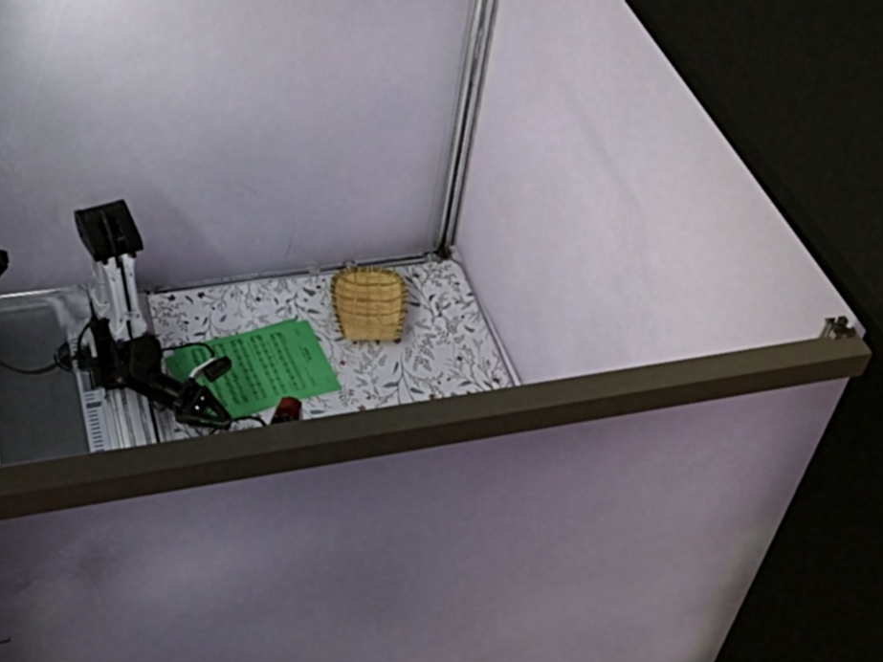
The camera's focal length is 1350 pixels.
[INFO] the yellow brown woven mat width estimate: 0.16 m.
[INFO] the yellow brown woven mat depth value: 2.93 m.
